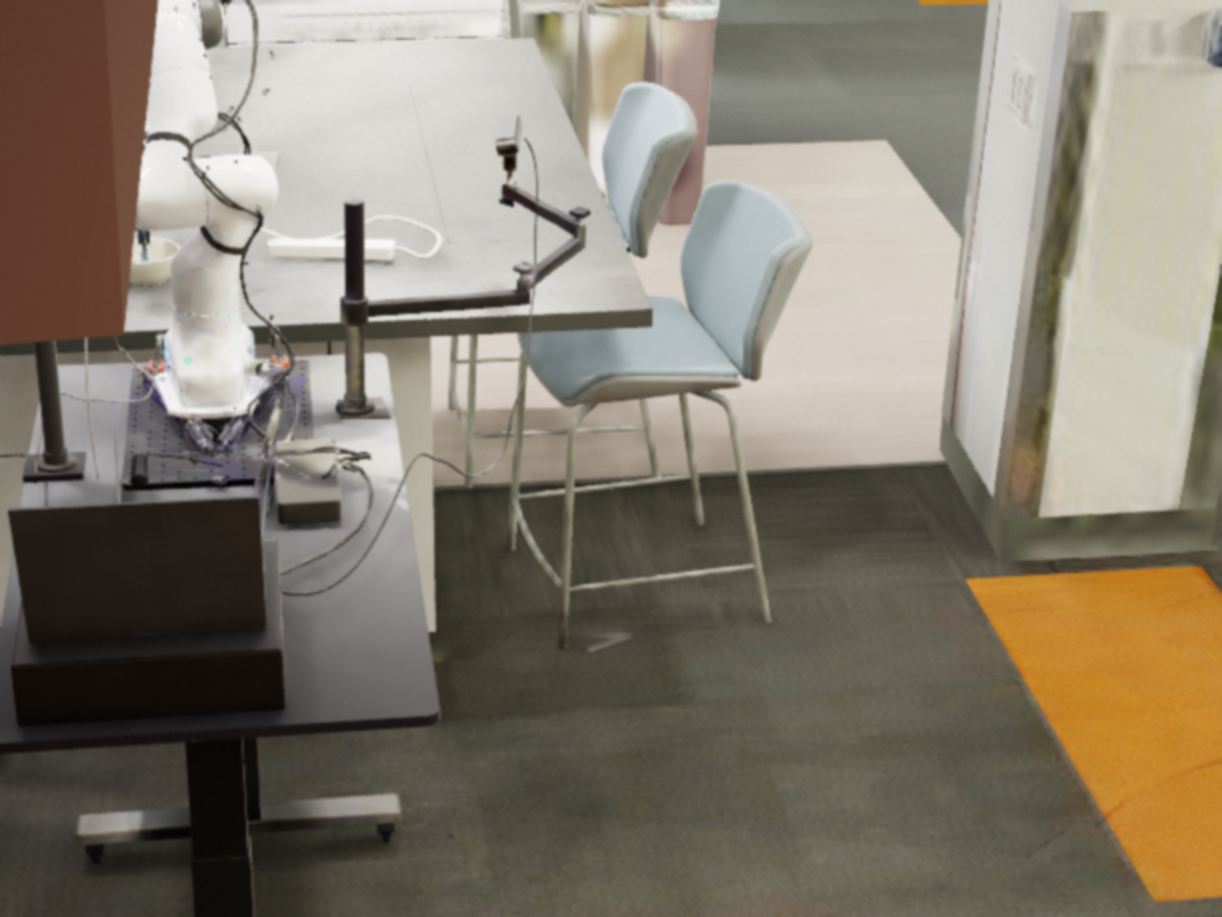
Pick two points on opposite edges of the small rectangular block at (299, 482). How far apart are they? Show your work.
Physical size ≈ 9.8 cm
Endpoints: (275, 484), (338, 479)
Apparent size = √((338 - 275)² + (484 - 479)²) = 63 px
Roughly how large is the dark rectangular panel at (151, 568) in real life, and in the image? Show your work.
Physical size ≈ 31.2 cm
Endpoints: (17, 576), (264, 562)
Apparent size = √((264 - 17)² + (576 - 562)²) = 247 px
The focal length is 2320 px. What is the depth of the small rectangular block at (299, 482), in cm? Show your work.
Distance = focal length · physical size / apparent size = 2320 · 9.8 / 63 = 360.9 cm
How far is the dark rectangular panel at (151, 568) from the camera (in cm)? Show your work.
Distance = focal length · physical size / apparent size = 2320 · 31.2 / 247 = 293.1 cm
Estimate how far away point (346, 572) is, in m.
3.434
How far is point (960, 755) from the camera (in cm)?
480.9
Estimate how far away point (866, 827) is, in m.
4.578
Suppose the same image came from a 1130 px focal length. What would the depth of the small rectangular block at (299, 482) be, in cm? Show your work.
Distance = focal length · physical size / apparent size = 1130 · 9.8 / 63 = 175.8 cm
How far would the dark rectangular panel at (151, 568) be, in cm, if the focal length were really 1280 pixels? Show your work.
Distance = focal length · physical size / apparent size = 1280 · 31.2 / 247 = 161.7 cm
